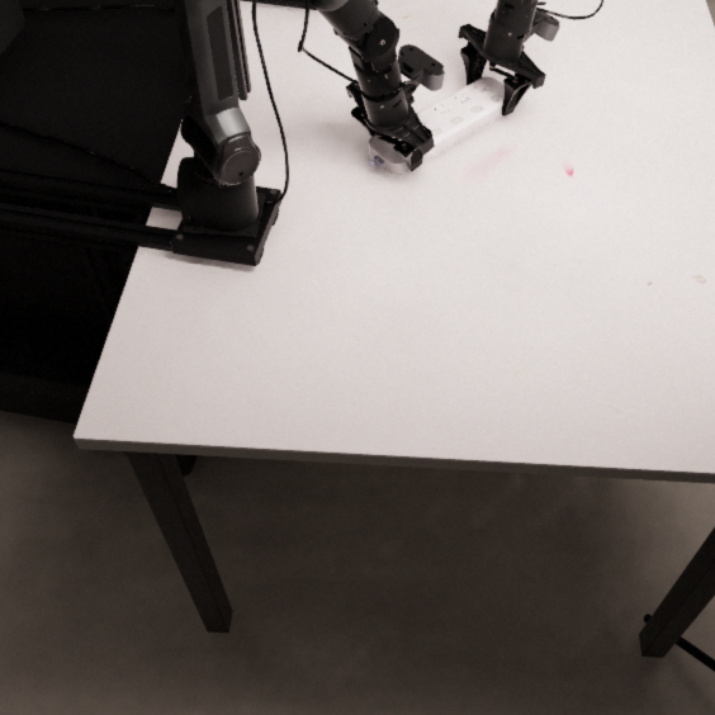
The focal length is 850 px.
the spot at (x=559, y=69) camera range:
134.3 cm.
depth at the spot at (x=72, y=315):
161.3 cm.
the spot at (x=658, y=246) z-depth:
112.1 cm.
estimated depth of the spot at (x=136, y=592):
166.0 cm.
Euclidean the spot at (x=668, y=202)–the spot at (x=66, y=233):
83.0 cm.
